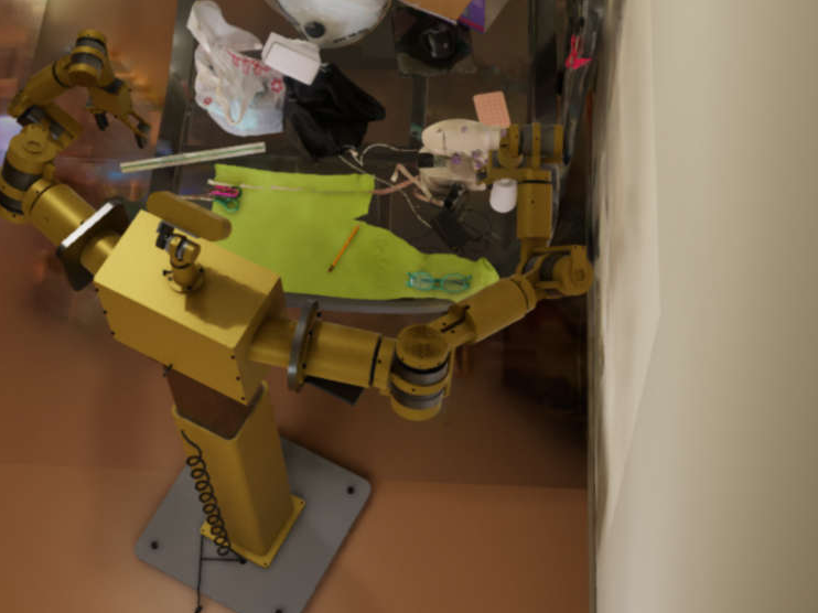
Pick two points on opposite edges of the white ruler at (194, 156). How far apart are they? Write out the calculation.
Physical size ≈ 33.5 cm
Edges: (121, 168), (265, 146)
Size in pixels = √((265 - 121)² + (168 - 146)²) = 146 px
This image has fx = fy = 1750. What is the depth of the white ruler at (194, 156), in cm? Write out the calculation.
Distance = focal length × physical size / size in pixels = 1750 × 33.5 / 146 = 401.5 cm
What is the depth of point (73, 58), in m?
3.56
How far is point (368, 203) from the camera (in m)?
3.92
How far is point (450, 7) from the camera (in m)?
3.91
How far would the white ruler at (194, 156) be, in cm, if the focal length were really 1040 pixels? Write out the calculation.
Distance = focal length × physical size / size in pixels = 1040 × 33.5 / 146 = 238.6 cm
